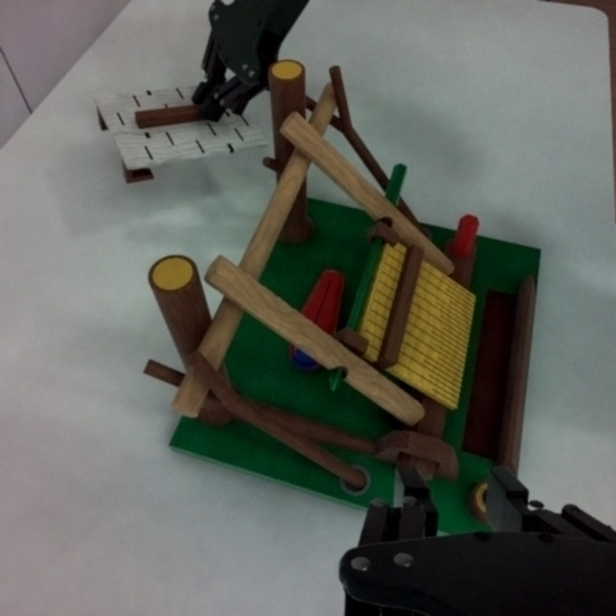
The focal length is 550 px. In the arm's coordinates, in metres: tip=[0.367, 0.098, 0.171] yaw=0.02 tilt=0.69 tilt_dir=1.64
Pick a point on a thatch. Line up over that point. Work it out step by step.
Thatch: pixel (428, 317)
Going straight down, the gripper lands at: (390, 571)
Offset right in the image ≈ 0.028 m
Offset up in the image ≈ 0.152 m
Image right, in the arm's axes = (cos(yaw), sin(yaw)) = (cos(0.02), sin(0.02)) = (1.000, 0.020)
Image up, in the arm's axes = (-sin(yaw), cos(yaw)) = (-0.020, 1.000)
Move = offset right · image right + offset up · image up = 0.028 · (1.000, 0.020) + 0.152 · (-0.020, 1.000) = (0.025, 0.153) m
Goal = tip + move = (0.367, 0.098) + (0.025, 0.153) = (0.392, 0.251) m
Distance to move = √(0.025² + 0.153²) = 0.155 m
Lined up already (within 0.02 m)? 0.155 ≥ 0.02, so no
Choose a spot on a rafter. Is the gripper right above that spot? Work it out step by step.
Rafter: pixel (380, 209)
Going straight down, the gripper lands at: (390, 571)
Offset right in the image ≈ -0.006 m
Offset up in the image ≈ 0.217 m
Image right, in the arm's axes = (cos(yaw), sin(yaw)) = (cos(0.02), sin(0.02)) = (1.000, 0.020)
Image up, in the arm's axes = (-sin(yaw), cos(yaw)) = (-0.020, 1.000)
Move = offset right · image right + offset up · image up = -0.006 · (1.000, 0.020) + 0.217 · (-0.020, 1.000) = (-0.010, 0.217) m
Goal = tip + move = (0.367, 0.098) + (-0.010, 0.217) = (0.357, 0.315) m
Distance to move = √((-0.010)² + 0.217²) = 0.217 m
Lined up (within 0.02 m)? 0.217 ≥ 0.02, so no
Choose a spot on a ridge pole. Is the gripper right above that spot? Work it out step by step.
Ridge pole: pixel (290, 176)
Going straight down, the gripper lands at: (390, 571)
Offset right in the image ≈ -0.068 m
Offset up in the image ≈ 0.210 m
Image right, in the arm's axes = (cos(yaw), sin(yaw)) = (cos(0.02), sin(0.02)) = (1.000, 0.020)
Image up, in the arm's axes = (-sin(yaw), cos(yaw)) = (-0.020, 1.000)
Move = offset right · image right + offset up · image up = -0.068 · (1.000, 0.020) + 0.210 · (-0.020, 1.000) = (-0.072, 0.209) m
Goal = tip + move = (0.367, 0.098) + (-0.072, 0.209) = (0.295, 0.307) m
Distance to move = √((-0.072)² + 0.209²) = 0.221 m
Lined up (within 0.02 m)? 0.221 ≥ 0.02, so no
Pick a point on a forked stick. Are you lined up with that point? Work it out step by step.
Forked stick: pixel (297, 442)
Going straight down, the gripper lands at: (390, 571)
Offset right in the image ≈ -0.059 m
Offset up in the image ≈ 0.057 m
Image right, in the arm's axes = (cos(yaw), sin(yaw)) = (cos(0.02), sin(0.02)) = (1.000, 0.020)
Image up, in the arm's axes = (-sin(yaw), cos(yaw)) = (-0.020, 1.000)
Move = offset right · image right + offset up · image up = -0.059 · (1.000, 0.020) + 0.057 · (-0.020, 1.000) = (-0.060, 0.056) m
Goal = tip + move = (0.367, 0.098) + (-0.060, 0.056) = (0.307, 0.154) m
Distance to move = √((-0.060)² + 0.056²) = 0.082 m
Lined up (within 0.02 m)? 0.082 ≥ 0.02, so no
